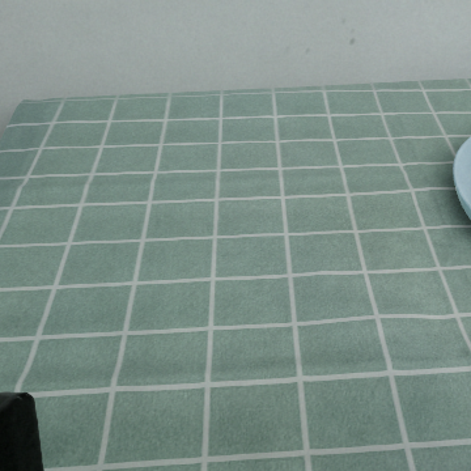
Q: How deep is point [64, 284] relative to the fingertips, in the gripper's pointing direction?
A: About 22.7 centimeters, forward only.
Q: Approach-axis distance from fingertips to point [80, 338], please.
A: Looks like 19.0 centimeters.
Q: i need the depth for point [32, 285]
A: That's 34.5 centimeters.
Q: left or right of the gripper, point [64, 284]?
A: Left.
Q: For point [32, 285], what's the left/right correction for the gripper?
A: It's 16.3 centimeters to the left.
